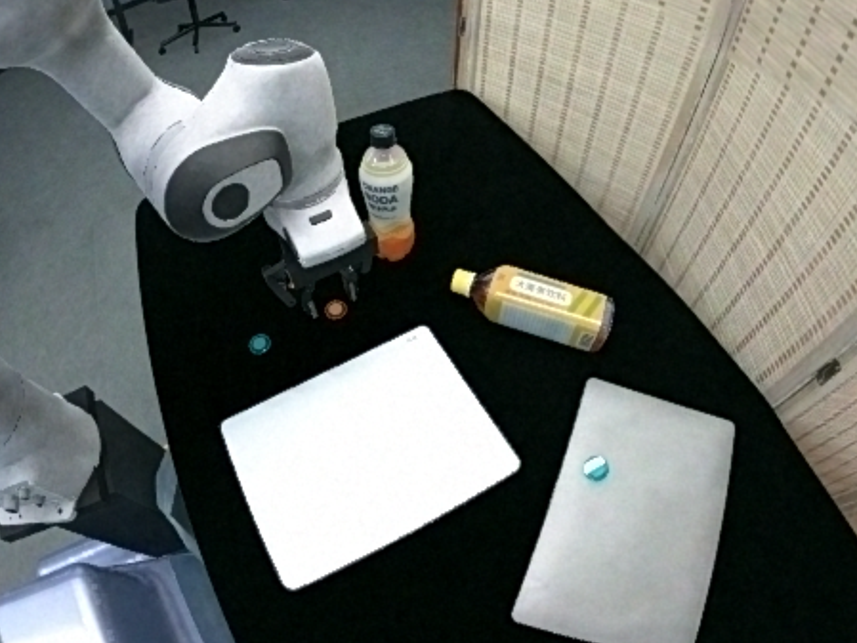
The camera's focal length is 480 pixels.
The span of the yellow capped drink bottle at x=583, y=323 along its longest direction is 0.185 meters.
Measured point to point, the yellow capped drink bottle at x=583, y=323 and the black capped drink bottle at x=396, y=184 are 0.279 meters apart.
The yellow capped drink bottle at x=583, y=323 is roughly 0.073 meters across.
